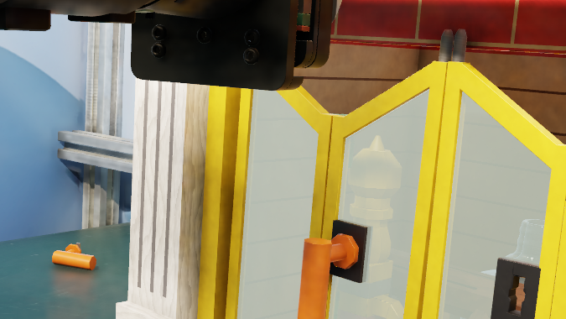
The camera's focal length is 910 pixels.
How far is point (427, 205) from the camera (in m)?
0.380
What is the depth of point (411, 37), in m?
0.394
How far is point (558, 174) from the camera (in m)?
0.338
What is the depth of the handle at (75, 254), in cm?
82.3
